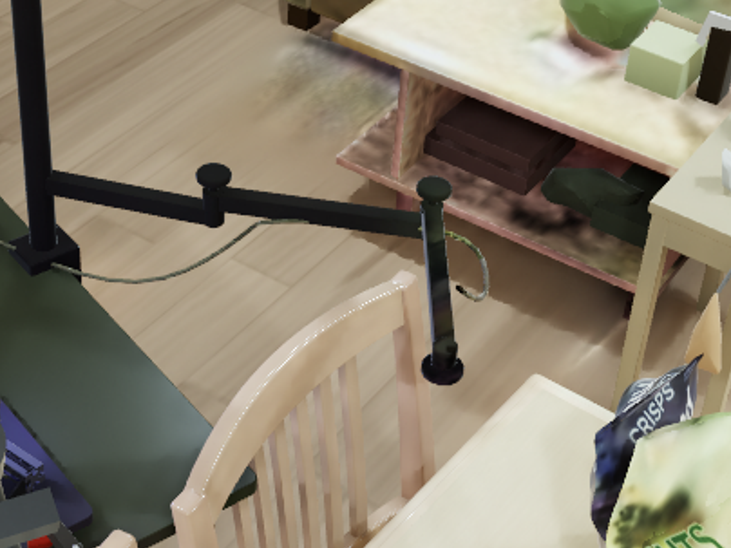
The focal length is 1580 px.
(1) Has the chair @ 304,373 got more than 87 centimetres of space between it and the camera? True or false?
Solution: True
(2) Has pixel 485,480 got more than 90 centimetres of space between it and the camera? True or false?
Solution: True
(3) Has pixel 722,127 got more than 640 centimetres of space between it and the camera? True or false?
Solution: False
(4) Has pixel 592,398 got more than 720 centimetres of space between it and the camera? True or false?
Solution: False
(5) Has pixel 51,252 got more than 400 centimetres of space between it and the camera? True or false?
Solution: False
(6) Has pixel 465,458 got more than 290 centimetres of space between it and the camera? True or false?
Solution: False
(7) What depth does the camera see pixel 572,512 at?
Solution: 175 centimetres
